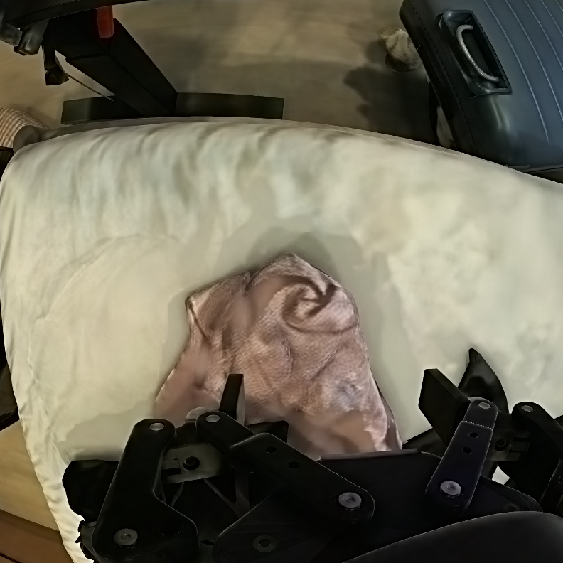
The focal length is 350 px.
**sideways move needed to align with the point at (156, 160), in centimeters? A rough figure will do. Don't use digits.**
Left: thirteen centimetres.

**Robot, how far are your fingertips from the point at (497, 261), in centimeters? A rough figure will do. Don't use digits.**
Twenty-four centimetres.

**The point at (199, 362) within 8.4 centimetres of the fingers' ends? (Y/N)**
N.

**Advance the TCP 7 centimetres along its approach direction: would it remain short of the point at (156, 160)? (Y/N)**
Y.

